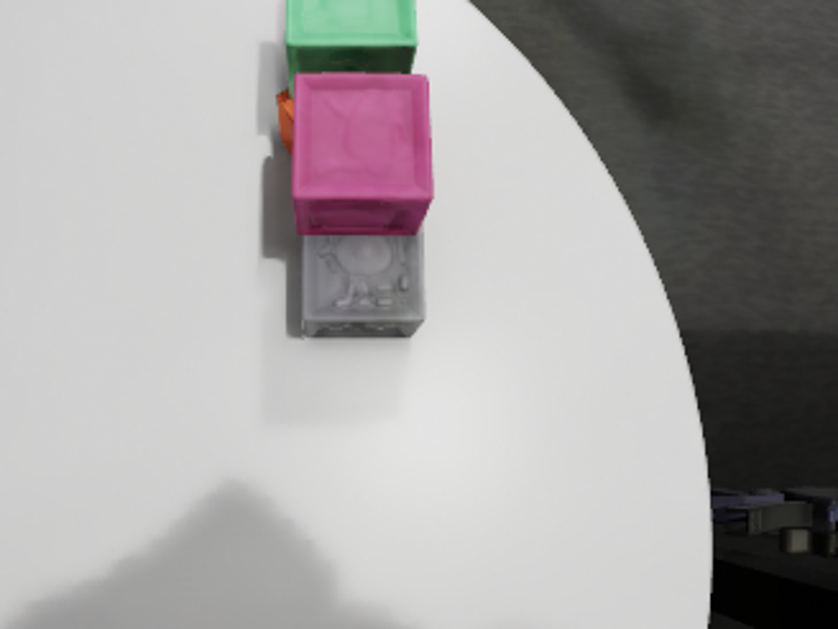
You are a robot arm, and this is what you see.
The distance from the gray block @ (346,269) to the pink block @ (364,121) is 7.3 centimeters.
Edge to edge, the gray block @ (346,269) spans 5.4 centimeters.
To fit around the pink block @ (364,121), the fingers should spread 5.4 centimeters.
